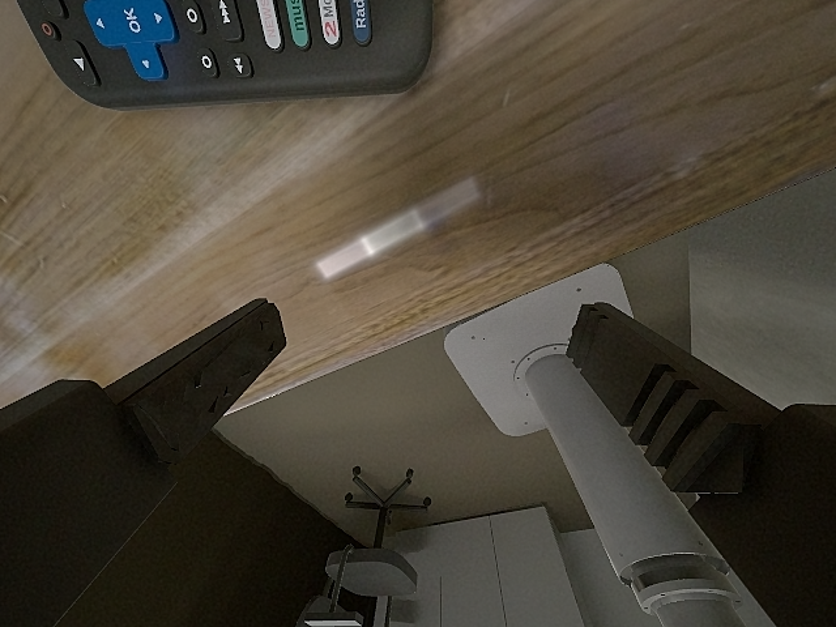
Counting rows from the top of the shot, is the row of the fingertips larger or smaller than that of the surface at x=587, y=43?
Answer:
larger
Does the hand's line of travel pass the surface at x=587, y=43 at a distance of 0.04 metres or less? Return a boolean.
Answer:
false
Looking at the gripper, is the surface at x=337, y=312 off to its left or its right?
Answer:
left
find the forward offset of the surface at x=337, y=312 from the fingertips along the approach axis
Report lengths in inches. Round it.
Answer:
3 inches
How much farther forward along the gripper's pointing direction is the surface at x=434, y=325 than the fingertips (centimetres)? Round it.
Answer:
7 centimetres
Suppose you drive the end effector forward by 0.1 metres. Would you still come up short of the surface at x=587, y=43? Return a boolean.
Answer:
false
